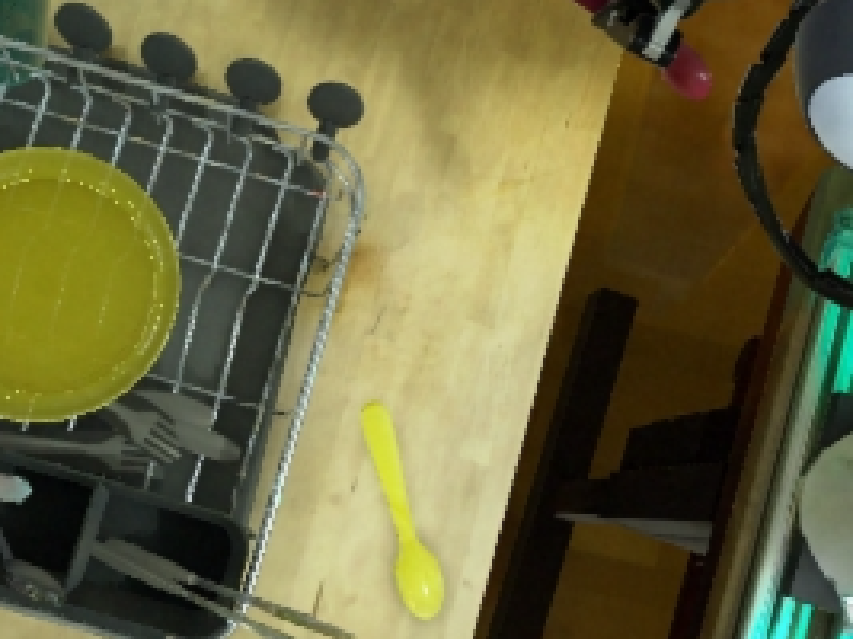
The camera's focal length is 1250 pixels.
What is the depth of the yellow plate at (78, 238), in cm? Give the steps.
Actual size ≈ 18.5 cm
Opposite edges: (39, 147), (39, 421)
Size in pixels = 421 − 147 = 274 px
Depth = focal length × actual size / size in pixels = 1250 × 18.5 / 274 = 84.4 cm
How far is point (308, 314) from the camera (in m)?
0.952
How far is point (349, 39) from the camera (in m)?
0.998
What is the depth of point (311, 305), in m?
0.953
